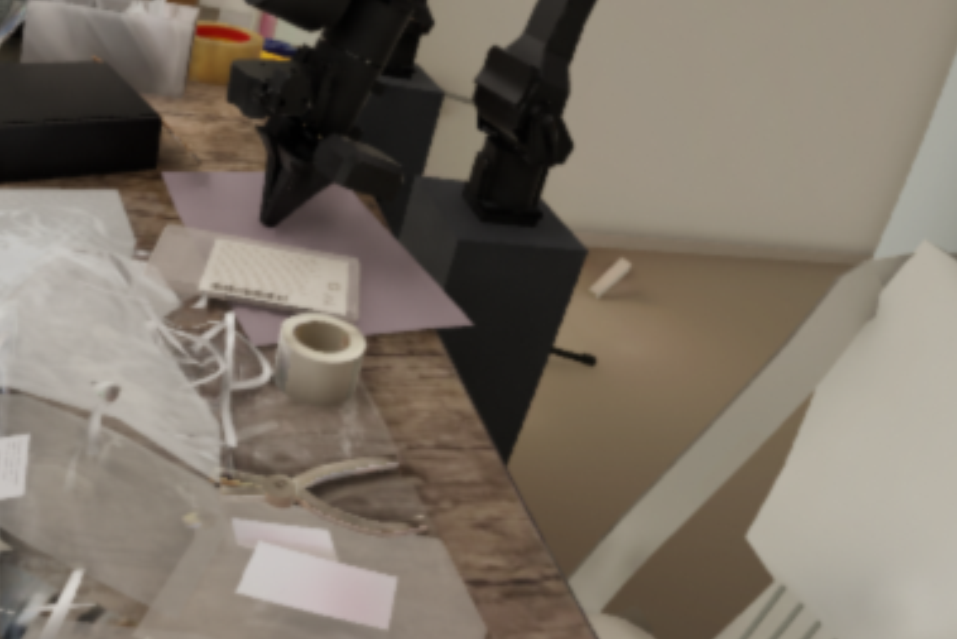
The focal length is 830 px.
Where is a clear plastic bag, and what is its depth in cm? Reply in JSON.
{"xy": [213, 253], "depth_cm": 58.4}
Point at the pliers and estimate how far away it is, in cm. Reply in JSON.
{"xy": [246, 486], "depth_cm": 39.7}
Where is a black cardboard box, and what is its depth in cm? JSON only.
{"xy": [39, 132], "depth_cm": 60.5}
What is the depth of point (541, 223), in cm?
83.9
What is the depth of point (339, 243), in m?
0.667
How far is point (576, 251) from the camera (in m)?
0.806
